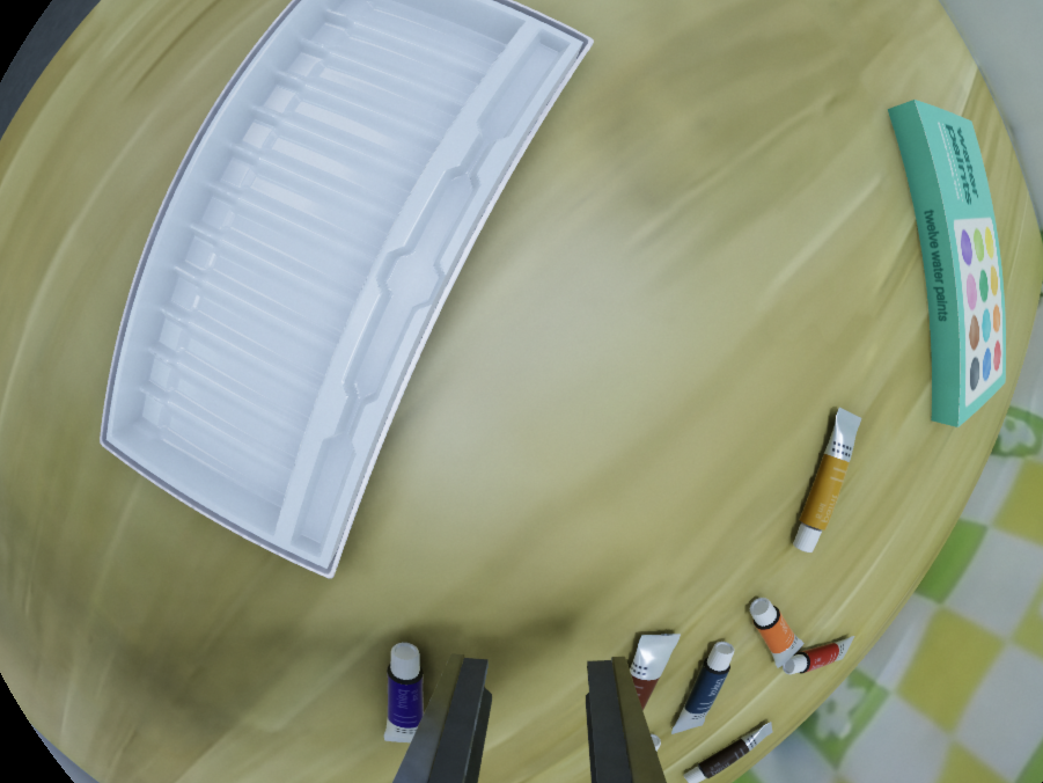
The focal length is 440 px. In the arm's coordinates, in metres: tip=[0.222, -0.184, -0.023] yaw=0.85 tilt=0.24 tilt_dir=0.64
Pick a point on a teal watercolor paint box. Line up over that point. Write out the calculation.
Teal watercolor paint box: at (926, 143)
Going straight down, the gripper lands at: (522, 626)
Error right in the picture ~ 0.203 m
Error up in the picture ~ 0.209 m
Picture right, in the arm's axes = (cos(yaw), sin(yaw)) = (cos(0.85), sin(0.85)) = (0.660, 0.751)
Picture up, in the arm's axes = (-sin(yaw), cos(yaw)) = (-0.751, 0.660)
Move = error right * picture right + error up * picture up = 0.203 * (0.660, 0.751) + 0.209 * (-0.751, 0.660) = (-0.023, 0.290) m
Target = tip + move = (0.222, -0.184) + (-0.023, 0.290) = (0.199, 0.106) m
Length of the move = sqrt((-0.023)**2 + 0.290**2) = 0.291 m
Lined up to begin with (within 0.02 m)? 0.291 >= 0.02, so no
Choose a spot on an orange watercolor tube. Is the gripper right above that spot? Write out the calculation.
Orange watercolor tube: at (787, 645)
Going straight down, the gripper lands at: (522, 626)
Error right in the picture ~ 0.129 m
Error up in the picture ~ -0.045 m
Picture right, in the arm's axes = (cos(yaw), sin(yaw)) = (cos(0.85), sin(0.85)) = (0.660, 0.751)
Picture up, in the arm's axes = (-sin(yaw), cos(yaw)) = (-0.751, 0.660)
Move = error right * picture right + error up * picture up = 0.129 * (0.660, 0.751) + (-0.045) * (-0.751, 0.660) = (0.119, 0.067) m
Target = tip + move = (0.222, -0.184) + (0.119, 0.067) = (0.341, -0.117) m
Length of the move = sqrt(0.119**2 + 0.067**2) = 0.137 m
Lined up (within 0.02 m)? 0.137 >= 0.02, so no
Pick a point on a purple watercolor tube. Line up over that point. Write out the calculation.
Purple watercolor tube: at (410, 708)
Going straight down, the gripper lands at: (522, 626)
Error right in the picture ~ -0.047 m
Error up in the picture ~ -0.029 m
Picture right, in the arm's axes = (cos(yaw), sin(yaw)) = (cos(0.85), sin(0.85)) = (0.660, 0.751)
Picture up, in the arm's axes = (-sin(yaw), cos(yaw)) = (-0.751, 0.660)
Move = error right * picture right + error up * picture up = -0.047 * (0.660, 0.751) + (-0.029) * (-0.751, 0.660) = (-0.009, -0.054) m
Target = tip + move = (0.222, -0.184) + (-0.009, -0.054) = (0.213, -0.238) m
Length of the move = sqrt((-0.009)**2 + (-0.054)**2) = 0.055 m
Lined up to begin with (within 0.02 m)? 0.055 >= 0.02, so no
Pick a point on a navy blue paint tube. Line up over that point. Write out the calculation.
Navy blue paint tube: at (700, 688)
Going straight down, the gripper lands at: (522, 626)
Error right in the picture ~ 0.081 m
Error up in the picture ~ -0.056 m
Picture right, in the arm's axes = (cos(yaw), sin(yaw)) = (cos(0.85), sin(0.85)) = (0.660, 0.751)
Picture up, in the arm's axes = (-sin(yaw), cos(yaw)) = (-0.751, 0.660)
Move = error right * picture right + error up * picture up = 0.081 * (0.660, 0.751) + (-0.056) * (-0.751, 0.660) = (0.096, 0.024) m
Target = tip + move = (0.222, -0.184) + (0.096, 0.024) = (0.318, -0.160) m
Length of the move = sqrt(0.096**2 + 0.024**2) = 0.099 m
Lined up to begin with (within 0.02 m)? 0.099 >= 0.02, so no
